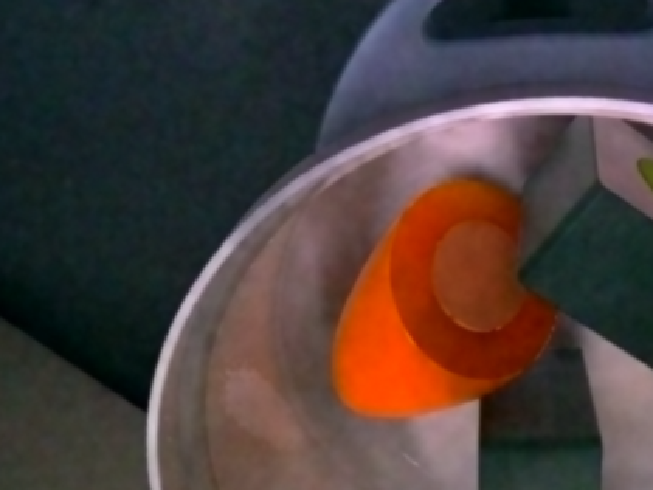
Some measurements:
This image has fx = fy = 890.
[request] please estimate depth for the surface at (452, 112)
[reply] approximately 0.104m
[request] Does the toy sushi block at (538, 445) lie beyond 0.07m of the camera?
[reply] yes
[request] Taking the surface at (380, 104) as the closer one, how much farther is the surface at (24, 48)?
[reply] approximately 0.059m
